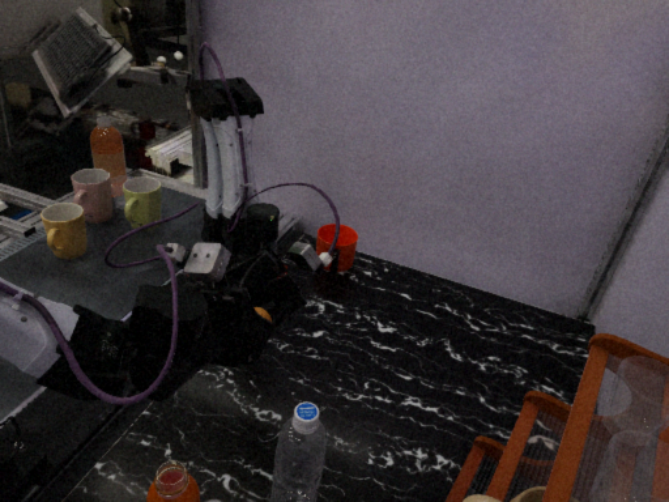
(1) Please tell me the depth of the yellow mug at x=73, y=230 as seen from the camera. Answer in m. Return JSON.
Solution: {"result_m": 1.111}
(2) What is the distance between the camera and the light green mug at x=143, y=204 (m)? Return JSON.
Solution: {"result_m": 1.219}
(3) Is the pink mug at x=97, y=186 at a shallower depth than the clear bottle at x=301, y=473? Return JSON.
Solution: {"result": false}
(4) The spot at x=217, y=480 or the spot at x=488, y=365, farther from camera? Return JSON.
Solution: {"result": "spot at x=488, y=365"}
